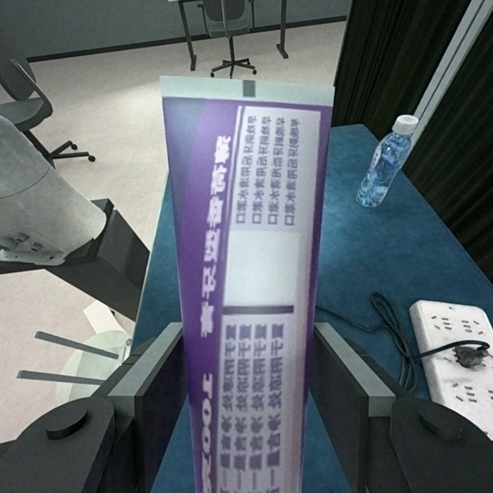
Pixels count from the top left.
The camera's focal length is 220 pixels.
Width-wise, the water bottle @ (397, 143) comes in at 50 mm.
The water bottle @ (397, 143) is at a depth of 368 mm.
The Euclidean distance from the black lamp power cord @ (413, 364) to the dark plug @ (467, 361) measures 57 mm.
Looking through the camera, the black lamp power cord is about 297 mm away.
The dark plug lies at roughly 271 mm from the camera.
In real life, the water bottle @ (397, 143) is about 147 mm long.
